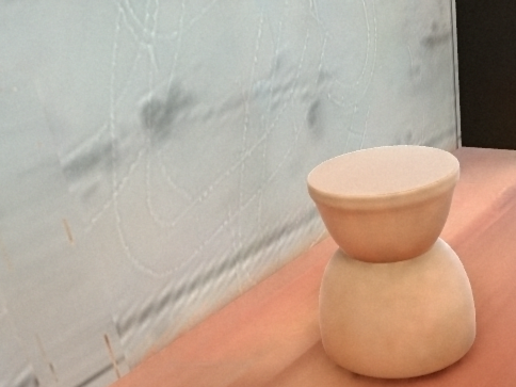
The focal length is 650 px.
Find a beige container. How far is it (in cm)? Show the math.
Pixel: (380, 283)
Edge pixels: (378, 147), (403, 378)
Size in the image = sqrt((403 - 378)**2 + (378 - 147)**2) = 232 px
Real size ~ 6.6 cm
Distance from the camera = focal length * real size / size in the image = 650 * 6.6 / 232 = 18.5 cm
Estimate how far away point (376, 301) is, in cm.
17.1
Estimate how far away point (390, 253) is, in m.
0.17
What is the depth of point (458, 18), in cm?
32.2
